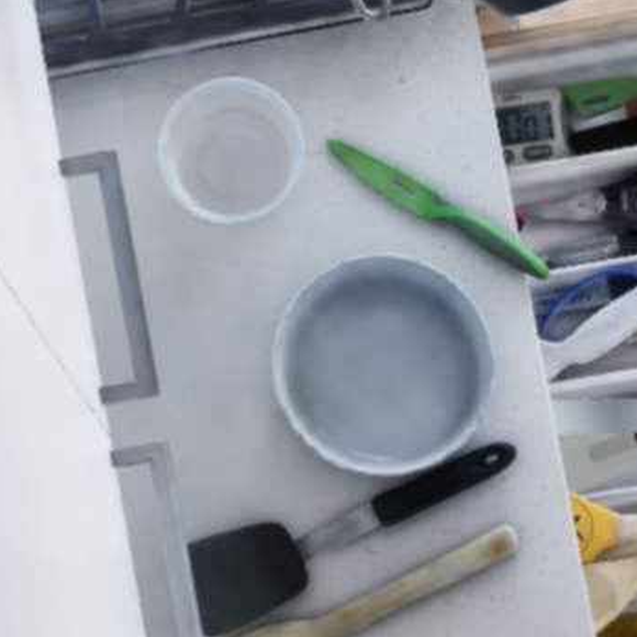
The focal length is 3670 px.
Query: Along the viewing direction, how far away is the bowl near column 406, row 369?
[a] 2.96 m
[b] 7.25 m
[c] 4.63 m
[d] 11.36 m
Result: a
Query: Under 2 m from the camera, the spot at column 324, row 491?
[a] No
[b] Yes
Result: a
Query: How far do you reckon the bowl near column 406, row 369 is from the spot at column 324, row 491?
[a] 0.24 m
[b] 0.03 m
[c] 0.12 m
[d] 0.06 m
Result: c
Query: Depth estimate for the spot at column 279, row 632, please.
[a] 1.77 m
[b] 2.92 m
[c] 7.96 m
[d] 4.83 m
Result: b
